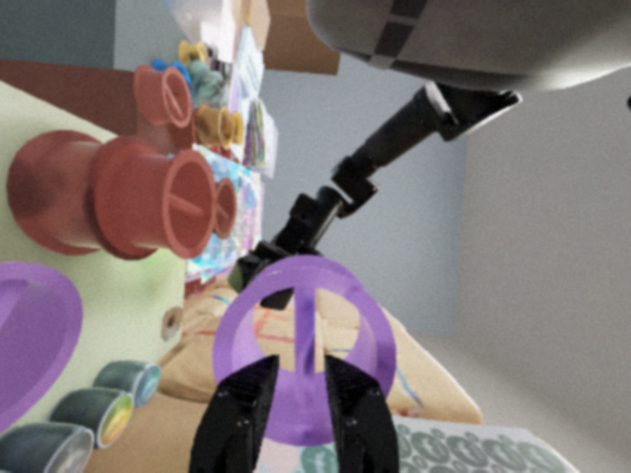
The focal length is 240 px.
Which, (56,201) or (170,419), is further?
(170,419)

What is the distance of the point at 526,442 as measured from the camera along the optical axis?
370 mm

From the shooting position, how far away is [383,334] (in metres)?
0.182

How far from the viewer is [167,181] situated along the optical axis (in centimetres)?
22.9

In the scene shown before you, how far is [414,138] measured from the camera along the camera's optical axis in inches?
19.81

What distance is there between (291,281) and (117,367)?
1.143 feet

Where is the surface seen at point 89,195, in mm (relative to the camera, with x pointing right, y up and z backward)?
(-210, 38, -217)

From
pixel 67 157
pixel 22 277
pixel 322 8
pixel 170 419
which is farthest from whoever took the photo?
pixel 170 419

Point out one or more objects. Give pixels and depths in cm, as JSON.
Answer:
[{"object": "red plastic reel", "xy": [37, 172], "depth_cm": 22.4}, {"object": "dark cylinder", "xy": [101, 419], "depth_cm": 26.8}]

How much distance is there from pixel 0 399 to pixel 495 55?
510 millimetres

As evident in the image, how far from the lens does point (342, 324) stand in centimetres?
81.4

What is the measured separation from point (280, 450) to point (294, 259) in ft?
0.761

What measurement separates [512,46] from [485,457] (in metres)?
0.484

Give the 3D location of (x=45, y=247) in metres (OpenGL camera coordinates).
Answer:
(-0.285, -0.012, -0.244)

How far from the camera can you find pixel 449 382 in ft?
1.725

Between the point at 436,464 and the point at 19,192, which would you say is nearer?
the point at 19,192

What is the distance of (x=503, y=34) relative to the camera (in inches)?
8.01

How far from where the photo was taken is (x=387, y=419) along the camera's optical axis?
113mm
